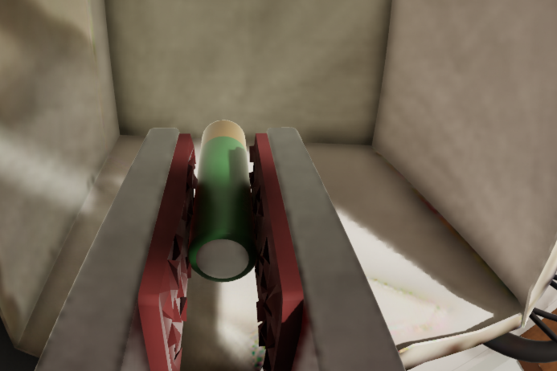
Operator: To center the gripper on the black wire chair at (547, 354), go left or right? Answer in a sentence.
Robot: To grasp the black wire chair at (547, 354), the jaws have to slide right.
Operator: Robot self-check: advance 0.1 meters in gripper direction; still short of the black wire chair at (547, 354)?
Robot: no
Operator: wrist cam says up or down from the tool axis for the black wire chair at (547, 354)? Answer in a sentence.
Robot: Judging by the wrist camera, the tool tip reaches alignment with the black wire chair at (547, 354) by moving down.
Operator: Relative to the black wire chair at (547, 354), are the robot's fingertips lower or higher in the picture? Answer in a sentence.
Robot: In the picture, the robot's fingertips appear higher than the black wire chair at (547, 354).
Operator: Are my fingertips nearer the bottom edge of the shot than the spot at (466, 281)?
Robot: No.
